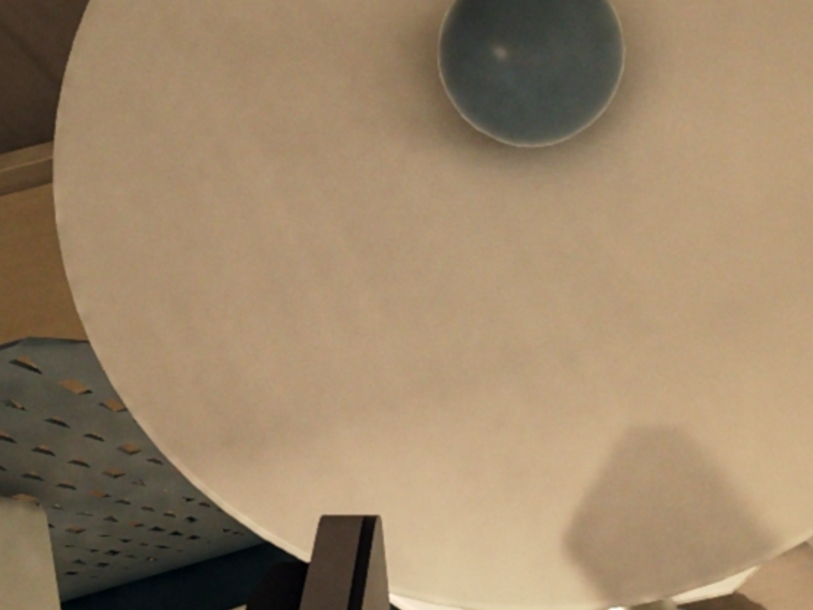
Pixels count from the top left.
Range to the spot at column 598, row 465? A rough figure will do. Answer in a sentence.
The camera depth at the spot at column 598, row 465 is 19 cm.
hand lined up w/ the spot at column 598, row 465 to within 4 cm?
Yep
